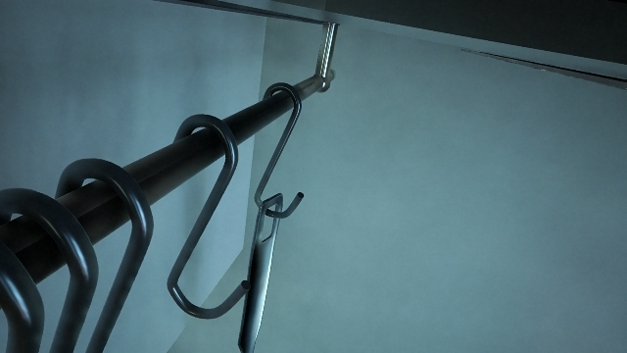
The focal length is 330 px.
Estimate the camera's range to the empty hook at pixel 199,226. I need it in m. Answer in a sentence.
I'd estimate 0.103 m.

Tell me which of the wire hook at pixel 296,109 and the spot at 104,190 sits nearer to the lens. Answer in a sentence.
The spot at 104,190 is nearer.

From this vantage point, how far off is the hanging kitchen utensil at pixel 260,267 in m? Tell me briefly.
Roughly 0.196 m from the viewpoint.

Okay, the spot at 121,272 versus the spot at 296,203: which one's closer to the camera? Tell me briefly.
The spot at 121,272, by the look of it.

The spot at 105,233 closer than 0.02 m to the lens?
No.

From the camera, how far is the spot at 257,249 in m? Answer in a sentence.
It's roughly 0.187 m from the lens.

